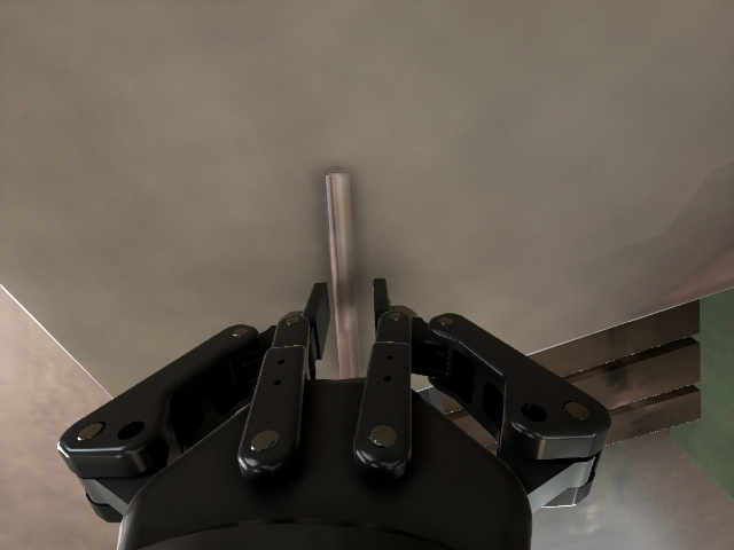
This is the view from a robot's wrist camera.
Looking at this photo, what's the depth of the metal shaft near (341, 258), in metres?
Approximately 0.16 metres.
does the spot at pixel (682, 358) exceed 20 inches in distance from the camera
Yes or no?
Yes.
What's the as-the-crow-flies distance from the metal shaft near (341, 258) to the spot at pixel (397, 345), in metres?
The distance is about 0.07 metres.
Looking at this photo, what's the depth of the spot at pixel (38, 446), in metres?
Around 1.22 metres.
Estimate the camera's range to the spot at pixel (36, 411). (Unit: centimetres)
Approximately 115 centimetres.
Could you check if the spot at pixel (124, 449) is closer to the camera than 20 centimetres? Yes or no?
Yes.
